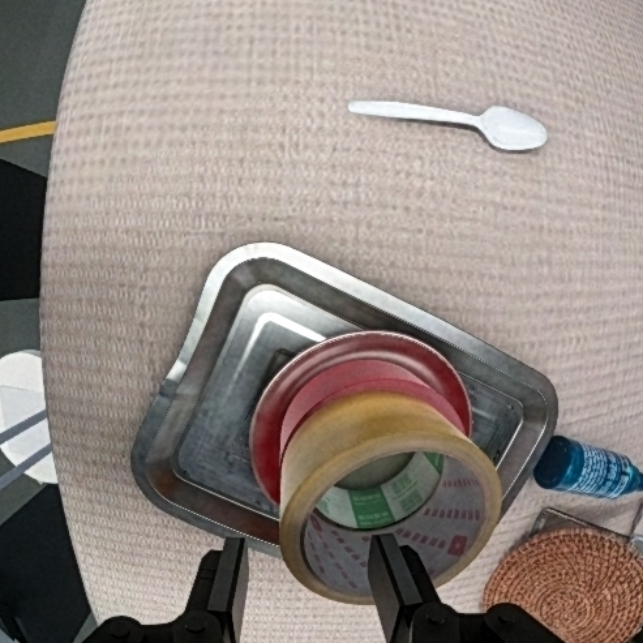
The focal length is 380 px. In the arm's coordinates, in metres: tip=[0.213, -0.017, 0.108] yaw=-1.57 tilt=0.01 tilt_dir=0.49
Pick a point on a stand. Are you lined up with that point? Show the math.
Stand: pixel (638, 539)
Going straight down, the gripper lands at: (303, 472)
Gap right in the picture ≈ 0.255 m
Gap up in the picture ≈ -0.091 m
Picture right, in the arm's axes = (cos(yaw), sin(yaw)) = (cos(-1.57), sin(-1.57)) = (0.001, -1.000)
Picture up, in the arm's axes = (-sin(yaw), cos(yaw)) = (1.000, 0.001)
Move = gap right × picture right + gap up × picture up = 0.255 × (0.001, -1.000) + (-0.091) × (1.000, 0.001) = (-0.091, -0.255) m
Goal = tip + move = (0.213, -0.017) + (-0.091, -0.255) = (0.122, -0.272) m
Length of the move = √((-0.091)² + (-0.255)²) = 0.271 m
Lined up (within 0.02 m)? 0.271 ≥ 0.02, so no
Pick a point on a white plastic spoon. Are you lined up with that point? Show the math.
White plastic spoon: pixel (509, 133)
Going straight down, the gripper lands at: (303, 472)
Gap right in the picture ≈ 0.144 m
Gap up in the picture ≈ 0.199 m
Picture right, in the arm's axes = (cos(yaw), sin(yaw)) = (cos(-1.57), sin(-1.57)) = (0.001, -1.000)
Picture up, in the arm's axes = (-sin(yaw), cos(yaw)) = (1.000, 0.001)
Move = gap right × picture right + gap up × picture up = 0.144 × (0.001, -1.000) + 0.199 × (1.000, 0.001) = (0.199, -0.144) m
Goal = tip + move = (0.213, -0.017) + (0.199, -0.144) = (0.412, -0.161) m
Length of the move = √(0.199² + (-0.144)²) = 0.246 m
Lined up (within 0.02 m)? 0.246 ≥ 0.02, so no
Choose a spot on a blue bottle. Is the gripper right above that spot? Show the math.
Blue bottle: pixel (568, 471)
Going straight down, the gripper lands at: (303, 472)
Gap right in the picture ≈ 0.181 m
Gap up in the picture ≈ -0.030 m
Picture right, in the arm's axes = (cos(yaw), sin(yaw)) = (cos(-1.57), sin(-1.57)) = (0.001, -1.000)
Picture up, in the arm's axes = (-sin(yaw), cos(yaw)) = (1.000, 0.001)
Move = gap right × picture right + gap up × picture up = 0.181 × (0.001, -1.000) + (-0.030) × (1.000, 0.001) = (-0.030, -0.181) m
Goal = tip + move = (0.213, -0.017) + (-0.030, -0.181) = (0.183, -0.198) m
Length of the move = √((-0.030)² + (-0.181)²) = 0.183 m
Lined up (within 0.02 m)? 0.183 ≥ 0.02, so no
